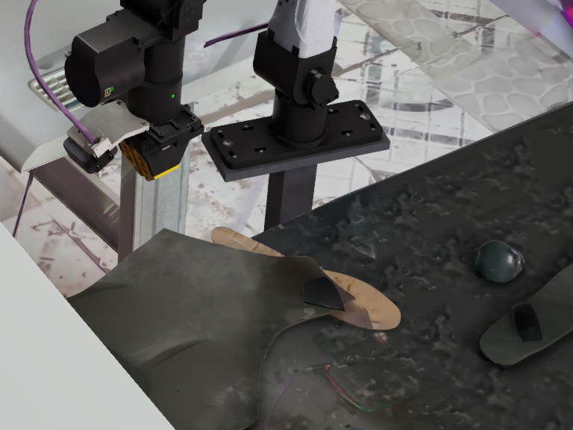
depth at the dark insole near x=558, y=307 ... 1.9 m.
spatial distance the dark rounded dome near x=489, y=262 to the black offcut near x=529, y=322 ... 0.1 m.
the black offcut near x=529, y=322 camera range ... 1.9 m.
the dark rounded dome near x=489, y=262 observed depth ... 2.0 m.
